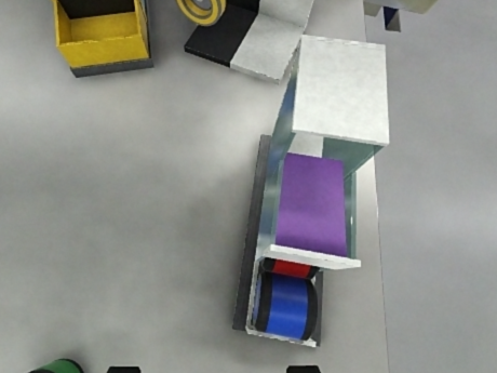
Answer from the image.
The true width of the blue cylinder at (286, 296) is 0.045 m.
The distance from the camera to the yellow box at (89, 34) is 0.293 m.
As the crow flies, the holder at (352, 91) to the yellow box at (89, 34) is 0.279 m.
